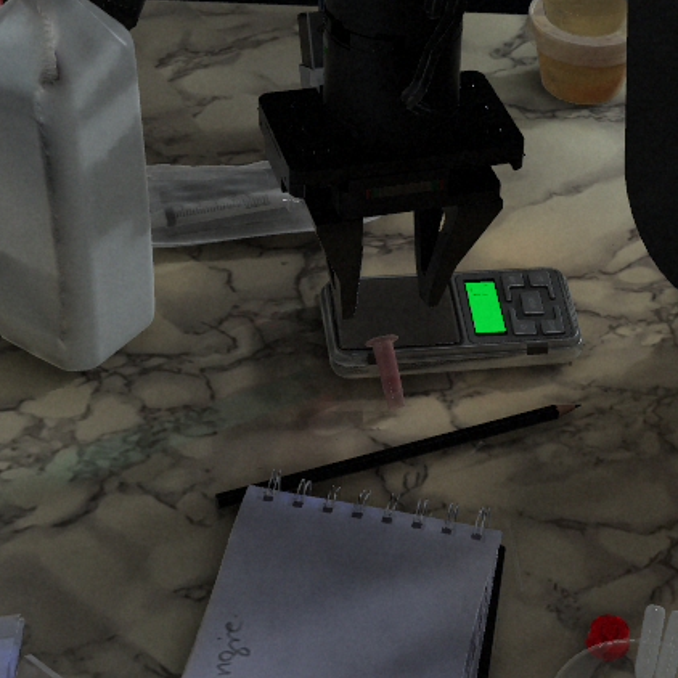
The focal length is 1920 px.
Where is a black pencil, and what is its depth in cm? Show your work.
Position in the image: (360, 465)
Edge pixels: (279, 485), (580, 404)
Size in pixels = √((580 − 279)² + (485 − 404)²) = 312 px
Real size ≈ 14.6 cm
Depth = focal length × real size ÷ size in pixels = 1920 × 14.6 ÷ 312 = 89.8 cm
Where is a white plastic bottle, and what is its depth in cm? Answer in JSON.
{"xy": [89, 288], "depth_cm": 85.3}
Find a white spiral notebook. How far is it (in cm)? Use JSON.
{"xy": [351, 651], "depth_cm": 75.6}
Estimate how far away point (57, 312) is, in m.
0.86
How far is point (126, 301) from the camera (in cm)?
88.2
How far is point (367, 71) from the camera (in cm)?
77.8
